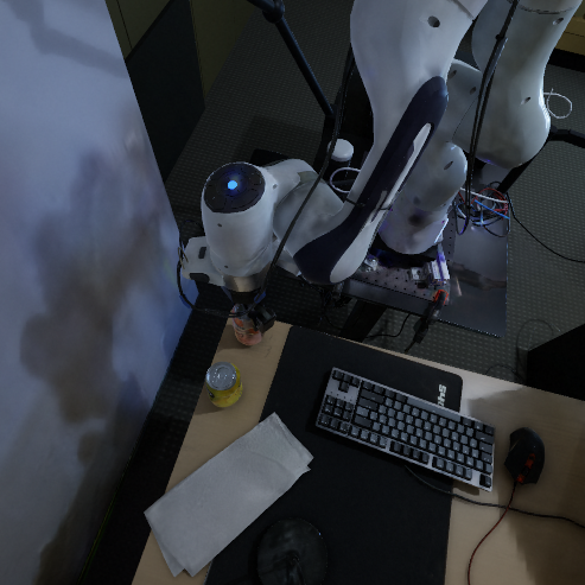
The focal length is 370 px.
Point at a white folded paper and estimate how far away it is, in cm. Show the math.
Location: (243, 469)
Endpoints: (200, 466), (250, 524)
Span in pixels = sqrt((250 - 200)**2 + (524 - 466)**2) = 77 px
Actual span ~ 13.6 cm
Distance from the camera = focal length * actual span / span in pixels = 370 * 13.6 / 77 = 65.4 cm
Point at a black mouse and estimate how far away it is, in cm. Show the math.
Location: (528, 459)
Endpoints: (524, 427), (524, 485)
Span in pixels = 485 - 427 = 58 px
Actual span ~ 11.3 cm
Distance from the camera = focal length * actual span / span in pixels = 370 * 11.3 / 58 = 72.1 cm
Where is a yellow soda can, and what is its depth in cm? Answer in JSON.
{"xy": [224, 379], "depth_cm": 66.3}
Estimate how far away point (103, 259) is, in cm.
90.5
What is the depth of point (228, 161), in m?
2.078
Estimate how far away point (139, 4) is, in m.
1.430
